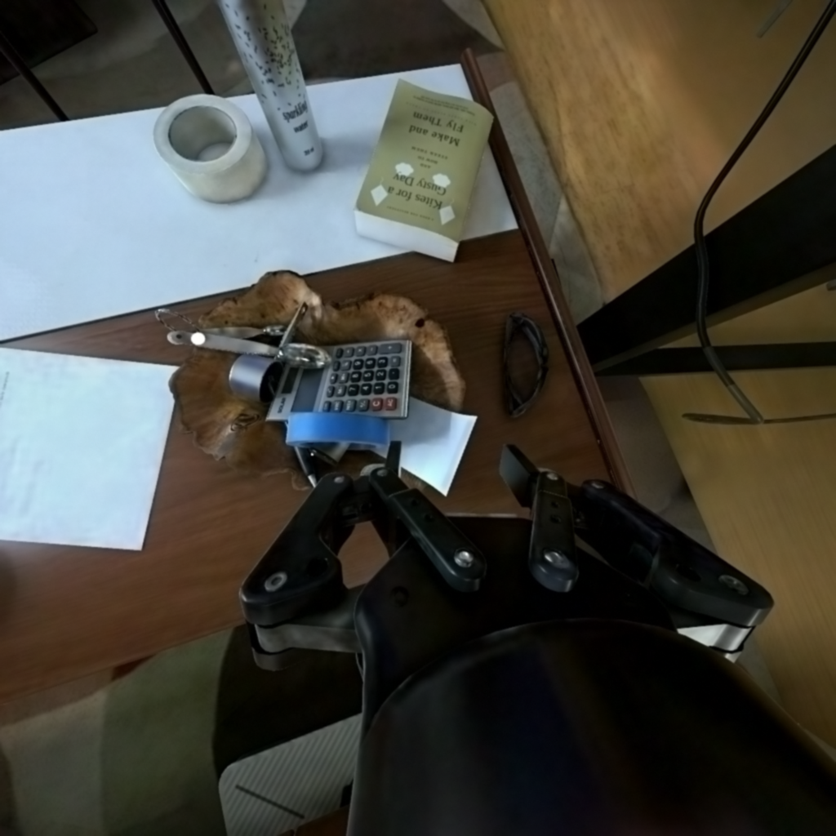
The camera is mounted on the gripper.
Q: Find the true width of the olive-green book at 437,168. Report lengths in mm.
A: 138mm
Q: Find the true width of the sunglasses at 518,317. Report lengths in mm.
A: 54mm
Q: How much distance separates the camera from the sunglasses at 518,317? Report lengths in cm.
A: 31.4cm
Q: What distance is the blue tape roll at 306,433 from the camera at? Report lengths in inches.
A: 8.1in
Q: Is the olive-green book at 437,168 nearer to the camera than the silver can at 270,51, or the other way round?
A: the silver can
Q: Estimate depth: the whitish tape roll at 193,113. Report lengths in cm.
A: 31.4cm
